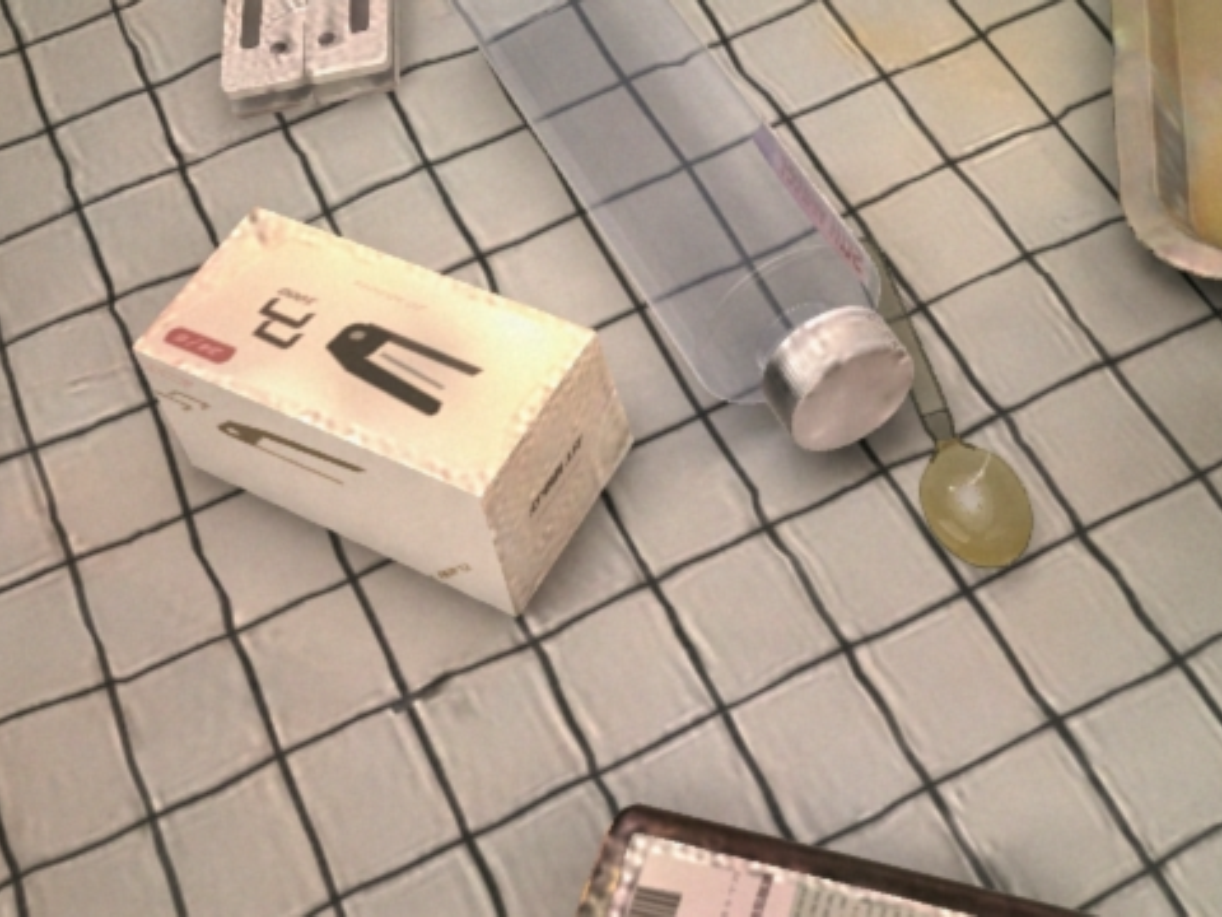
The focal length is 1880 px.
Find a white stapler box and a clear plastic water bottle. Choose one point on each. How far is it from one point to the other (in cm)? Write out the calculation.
White stapler box: pixel (495, 385), depth ≈ 51.8 cm
Clear plastic water bottle: pixel (658, 182), depth ≈ 55.3 cm
Gap across the image ≈ 7.5 cm
Depth gap = 55.3 − 51.8 = 3.5 cm
Distance = √(gap across the image² + depth gap²) = √(7.5² + 3.5²) = 8.3 cm
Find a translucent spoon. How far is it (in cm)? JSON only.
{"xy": [986, 526], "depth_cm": 54.0}
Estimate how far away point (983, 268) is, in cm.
59.3
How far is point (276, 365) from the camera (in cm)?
53.2
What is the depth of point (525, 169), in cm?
64.3
